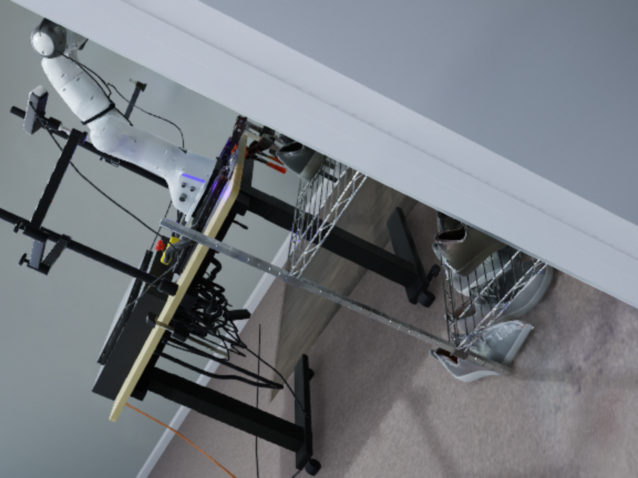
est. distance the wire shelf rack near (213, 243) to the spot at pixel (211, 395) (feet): 4
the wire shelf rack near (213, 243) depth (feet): 5
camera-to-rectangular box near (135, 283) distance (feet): 8
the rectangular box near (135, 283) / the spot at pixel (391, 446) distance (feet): 3
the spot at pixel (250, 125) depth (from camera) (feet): 8
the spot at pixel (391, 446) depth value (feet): 7
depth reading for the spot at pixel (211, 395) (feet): 9
